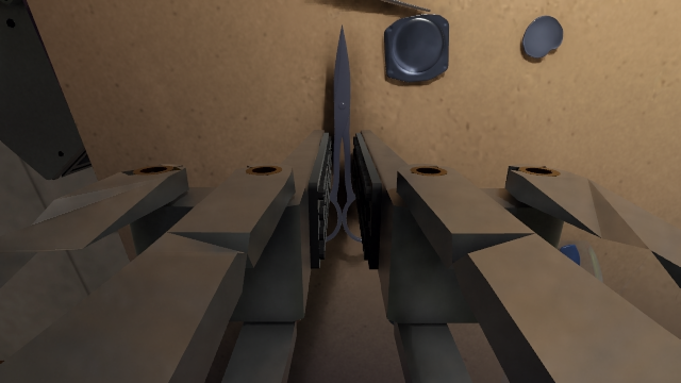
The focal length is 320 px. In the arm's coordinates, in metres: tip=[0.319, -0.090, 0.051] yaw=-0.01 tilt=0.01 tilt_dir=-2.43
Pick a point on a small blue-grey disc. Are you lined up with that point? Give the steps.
Small blue-grey disc: pixel (548, 31)
Spot straight below the gripper: (342, 151)
Gap right in the picture ≈ 0.082 m
Gap up in the picture ≈ 0.049 m
Picture right, in the arm's axes = (cos(yaw), sin(yaw)) = (cos(-0.01), sin(-0.01)) = (1.000, -0.010)
Picture up, in the arm's axes = (-sin(yaw), cos(yaw)) = (0.010, 1.000)
Move = gap right × picture right + gap up × picture up = 0.082 × (1.000, -0.010) + 0.049 × (0.010, 1.000) = (0.082, 0.048) m
Target = tip + move = (0.319, -0.090) + (0.082, 0.048) = (0.401, -0.042) m
Distance to move = √(0.082² + 0.048²) = 0.095 m
Lined up (within 0.02 m)? 0.095 ≥ 0.02, so no
